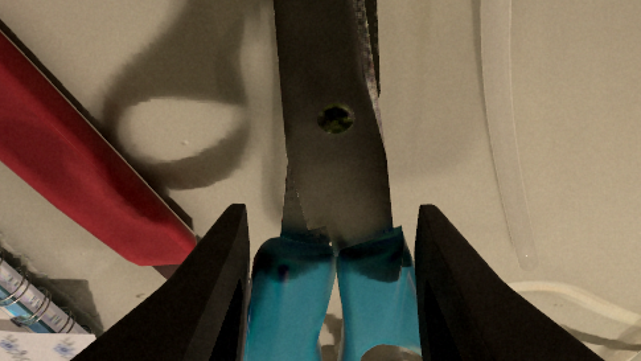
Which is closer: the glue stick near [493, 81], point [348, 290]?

point [348, 290]

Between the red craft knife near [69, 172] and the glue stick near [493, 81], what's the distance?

approx. 12.2 centimetres

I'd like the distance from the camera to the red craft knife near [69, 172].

approx. 19.9 centimetres

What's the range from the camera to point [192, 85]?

approx. 19.6 centimetres

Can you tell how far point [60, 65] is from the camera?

approx. 19.2 centimetres

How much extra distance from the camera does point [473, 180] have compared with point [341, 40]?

approx. 11.6 centimetres

